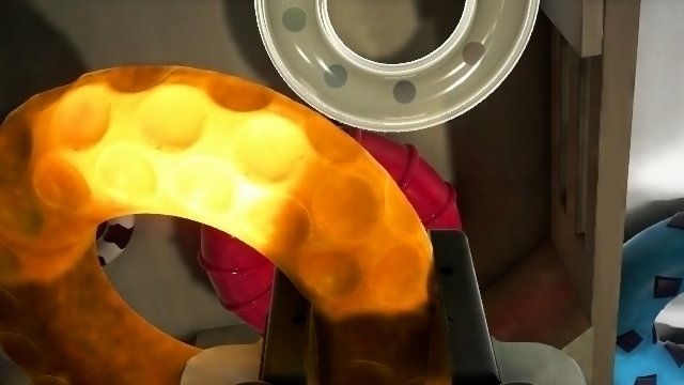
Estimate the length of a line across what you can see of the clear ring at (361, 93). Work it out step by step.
True size: about 7.2 cm
Edge pixels: (274, 65), (514, 65)
Size in the image = 514 - 274 = 240 px
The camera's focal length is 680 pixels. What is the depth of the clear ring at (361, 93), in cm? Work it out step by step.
Depth = focal length * true size / size in the image = 680 * 7.2 / 240 = 20.4 cm
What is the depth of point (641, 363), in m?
0.267
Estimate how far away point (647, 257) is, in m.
0.247
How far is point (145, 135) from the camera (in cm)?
9.6
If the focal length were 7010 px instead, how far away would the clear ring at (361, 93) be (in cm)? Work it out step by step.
Depth = focal length * true size / size in the image = 7010 * 7.2 / 240 = 210.3 cm
